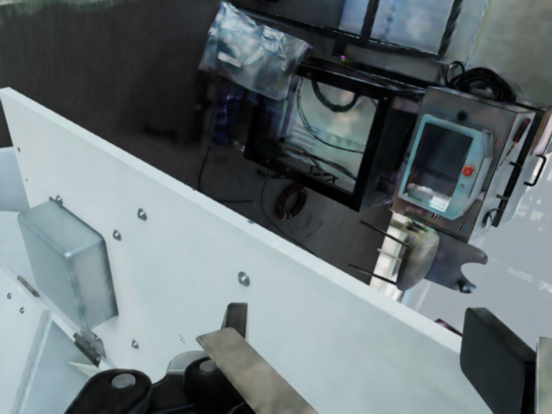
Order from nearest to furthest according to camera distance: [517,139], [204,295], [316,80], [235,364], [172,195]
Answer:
[235,364]
[172,195]
[204,295]
[517,139]
[316,80]

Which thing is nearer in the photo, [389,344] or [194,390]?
[194,390]

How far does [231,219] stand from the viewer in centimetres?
27.2

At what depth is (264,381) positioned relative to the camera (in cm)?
9.6

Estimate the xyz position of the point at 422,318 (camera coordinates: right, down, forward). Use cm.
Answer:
(6.2, 4.7, 21.4)

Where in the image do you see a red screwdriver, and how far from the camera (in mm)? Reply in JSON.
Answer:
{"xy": [522, 130], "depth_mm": 1623}

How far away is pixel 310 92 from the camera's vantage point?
6.802ft

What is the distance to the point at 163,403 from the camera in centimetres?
11.2

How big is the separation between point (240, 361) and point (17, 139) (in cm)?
41.1

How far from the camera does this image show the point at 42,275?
1.436ft

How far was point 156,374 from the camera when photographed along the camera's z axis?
0.43 meters

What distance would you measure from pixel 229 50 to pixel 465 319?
198.6cm

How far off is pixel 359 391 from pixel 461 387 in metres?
0.06

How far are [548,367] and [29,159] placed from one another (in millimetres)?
438

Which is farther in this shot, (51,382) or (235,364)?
(51,382)

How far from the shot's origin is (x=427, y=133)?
1.65m

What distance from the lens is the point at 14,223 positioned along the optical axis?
2.461ft

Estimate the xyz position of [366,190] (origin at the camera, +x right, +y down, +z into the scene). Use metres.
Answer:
(0.330, -0.059, 1.858)
